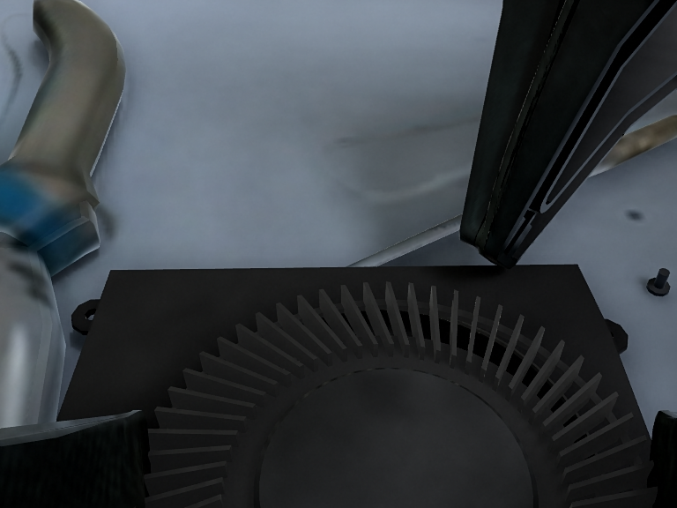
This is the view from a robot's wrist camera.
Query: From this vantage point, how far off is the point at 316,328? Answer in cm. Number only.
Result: 10.2
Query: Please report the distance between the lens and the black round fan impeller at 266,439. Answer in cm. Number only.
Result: 8.8
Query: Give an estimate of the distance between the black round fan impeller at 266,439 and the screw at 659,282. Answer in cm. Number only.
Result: 8.8
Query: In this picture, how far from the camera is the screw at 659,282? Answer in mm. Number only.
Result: 142
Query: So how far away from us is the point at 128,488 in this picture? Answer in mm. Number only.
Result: 74
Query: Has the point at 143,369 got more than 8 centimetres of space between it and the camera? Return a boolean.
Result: True
